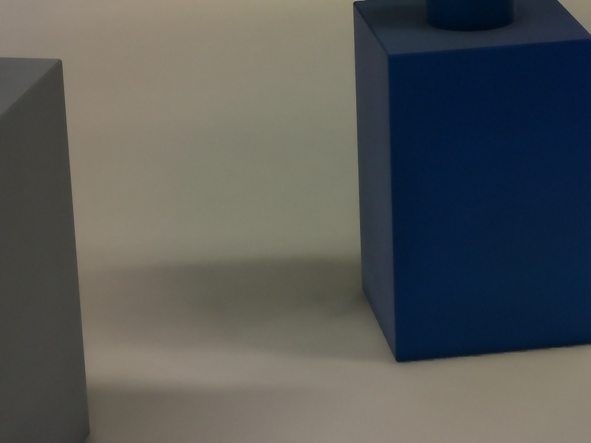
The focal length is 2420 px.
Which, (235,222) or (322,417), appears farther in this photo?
(235,222)

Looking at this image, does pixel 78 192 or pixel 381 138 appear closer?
pixel 381 138

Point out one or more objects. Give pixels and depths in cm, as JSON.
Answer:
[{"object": "blue block", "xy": [441, 88], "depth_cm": 50.6}]

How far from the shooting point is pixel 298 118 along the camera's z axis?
0.69m

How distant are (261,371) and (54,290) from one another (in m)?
0.07

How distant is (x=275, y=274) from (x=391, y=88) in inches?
3.46

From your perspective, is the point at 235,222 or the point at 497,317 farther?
the point at 235,222

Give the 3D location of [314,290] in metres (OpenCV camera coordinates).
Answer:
(0.005, 0.016, 0.567)

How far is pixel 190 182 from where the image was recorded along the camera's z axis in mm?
643

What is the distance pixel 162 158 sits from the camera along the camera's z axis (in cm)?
66.2

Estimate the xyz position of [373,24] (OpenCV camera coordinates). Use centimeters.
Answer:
(1.7, -4.3, 52.4)

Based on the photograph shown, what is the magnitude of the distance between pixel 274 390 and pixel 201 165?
150mm

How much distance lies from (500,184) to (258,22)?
0.28 meters

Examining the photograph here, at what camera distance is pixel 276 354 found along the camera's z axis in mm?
534

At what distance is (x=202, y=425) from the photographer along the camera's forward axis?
50.1cm

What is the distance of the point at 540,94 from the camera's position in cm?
51.0

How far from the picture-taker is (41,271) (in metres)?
0.46

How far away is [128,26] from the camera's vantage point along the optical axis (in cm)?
78.9
